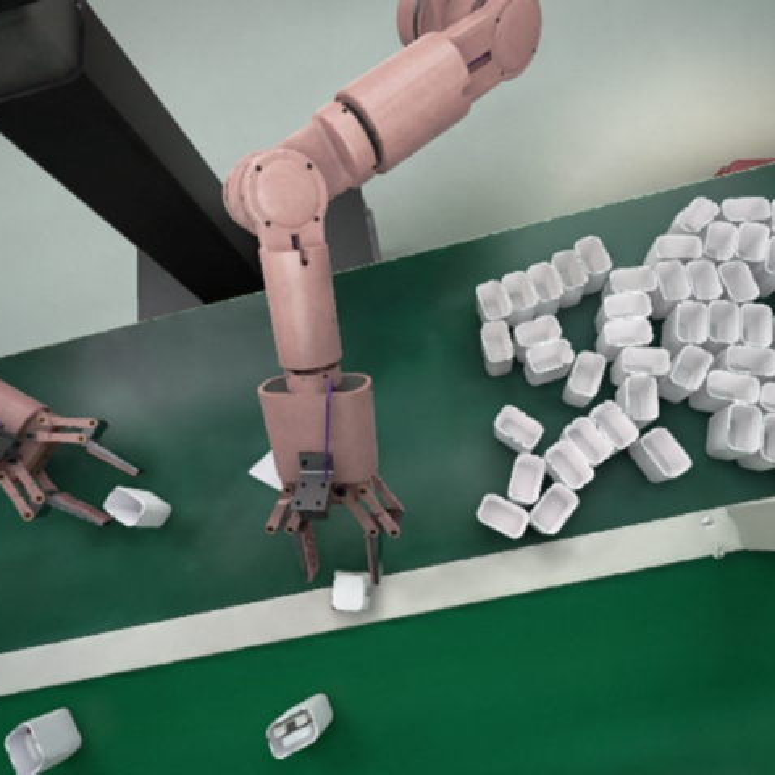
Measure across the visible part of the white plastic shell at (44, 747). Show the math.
Physical size: about 4.7 cm
Endpoints: (32, 718), (53, 765)
Size in pixels = sqrt((53 - 32)^2 + (765 - 718)^2) = 51 px
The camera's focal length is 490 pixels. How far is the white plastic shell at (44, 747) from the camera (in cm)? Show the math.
Depth = focal length * physical size / size in pixels = 490 * 4.7 / 51 = 45.2 cm
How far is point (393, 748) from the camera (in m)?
0.445
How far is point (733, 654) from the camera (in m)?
0.430
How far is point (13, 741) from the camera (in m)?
0.455
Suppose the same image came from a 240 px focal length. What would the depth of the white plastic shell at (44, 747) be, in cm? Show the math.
Depth = focal length * physical size / size in pixels = 240 * 4.7 / 51 = 22.1 cm
